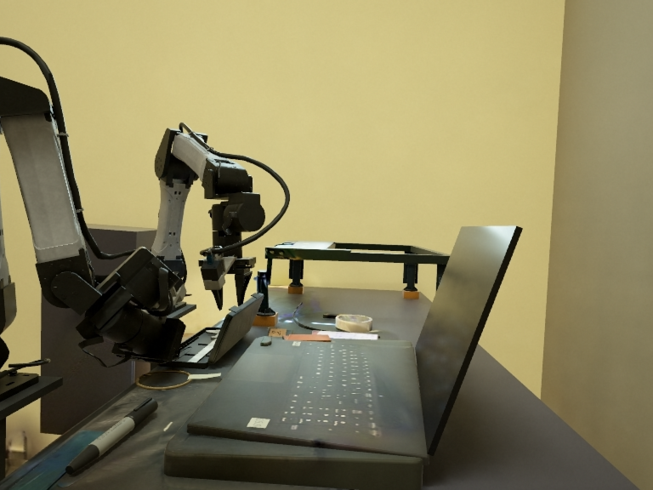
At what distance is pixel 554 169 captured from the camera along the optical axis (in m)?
1.75

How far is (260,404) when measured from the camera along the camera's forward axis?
54.1cm

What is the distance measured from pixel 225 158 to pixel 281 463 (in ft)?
2.16

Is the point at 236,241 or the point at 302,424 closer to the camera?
the point at 302,424

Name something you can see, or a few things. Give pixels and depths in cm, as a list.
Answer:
- white masking tape roll (363, 327): 107.0 cm
- marker pen (105, 440): 47.9 cm
- black laptop stand (233, 457): 44.0 cm

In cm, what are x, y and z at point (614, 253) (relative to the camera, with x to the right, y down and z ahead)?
(83.3, 2.4, 134.3)

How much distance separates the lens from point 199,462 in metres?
0.44

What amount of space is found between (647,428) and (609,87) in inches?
38.18

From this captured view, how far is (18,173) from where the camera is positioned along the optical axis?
1.831 ft

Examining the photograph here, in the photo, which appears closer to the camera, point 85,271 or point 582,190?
point 85,271

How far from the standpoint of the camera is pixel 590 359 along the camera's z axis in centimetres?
144.7

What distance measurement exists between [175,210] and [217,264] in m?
0.36

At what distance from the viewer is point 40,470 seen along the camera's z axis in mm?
441

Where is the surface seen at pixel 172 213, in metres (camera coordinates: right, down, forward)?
(-0.371, -0.074, 1.098)

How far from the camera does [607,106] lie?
141.0cm

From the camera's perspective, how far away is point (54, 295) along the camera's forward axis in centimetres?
57.3

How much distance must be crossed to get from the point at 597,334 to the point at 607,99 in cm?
71.8

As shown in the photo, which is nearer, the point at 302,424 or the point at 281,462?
the point at 281,462
